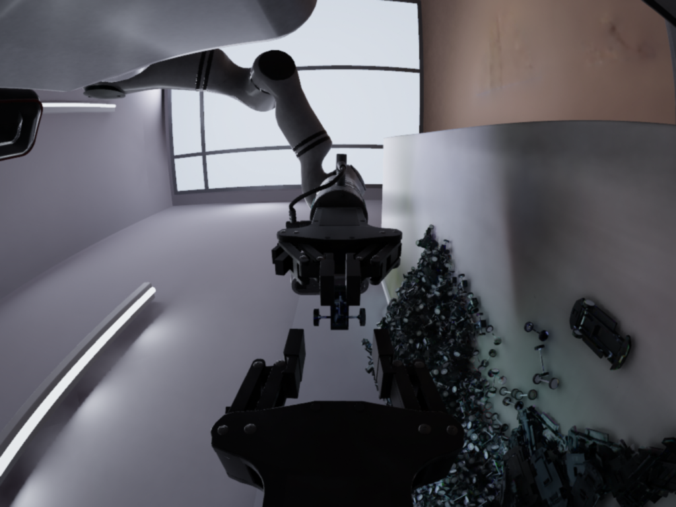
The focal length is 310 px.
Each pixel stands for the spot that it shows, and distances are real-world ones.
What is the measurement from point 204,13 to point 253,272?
4.606 feet

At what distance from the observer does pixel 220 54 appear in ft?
1.147

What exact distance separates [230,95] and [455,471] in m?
0.604

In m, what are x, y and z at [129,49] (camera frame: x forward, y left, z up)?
(0.139, 0.139, 0.137)

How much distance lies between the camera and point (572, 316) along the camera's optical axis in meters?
0.187

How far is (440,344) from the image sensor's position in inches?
16.99

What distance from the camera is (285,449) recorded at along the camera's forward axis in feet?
0.275

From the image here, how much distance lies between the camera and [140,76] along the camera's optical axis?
1.014 ft

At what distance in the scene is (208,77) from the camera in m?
0.352

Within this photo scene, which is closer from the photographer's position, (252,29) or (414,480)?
(414,480)

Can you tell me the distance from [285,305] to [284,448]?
110.9 centimetres

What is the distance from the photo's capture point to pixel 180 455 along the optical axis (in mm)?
509

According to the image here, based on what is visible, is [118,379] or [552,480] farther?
[118,379]

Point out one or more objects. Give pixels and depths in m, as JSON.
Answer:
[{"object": "dark chassis", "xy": [613, 343], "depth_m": 0.142}, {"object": "black rectangular block", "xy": [340, 298], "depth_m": 0.158}]

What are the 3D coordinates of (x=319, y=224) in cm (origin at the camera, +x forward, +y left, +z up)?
(23.0, 1.4, 2.2)

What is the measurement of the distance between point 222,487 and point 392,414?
593 mm

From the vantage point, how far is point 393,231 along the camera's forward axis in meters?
0.212

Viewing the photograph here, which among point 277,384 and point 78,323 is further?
point 78,323
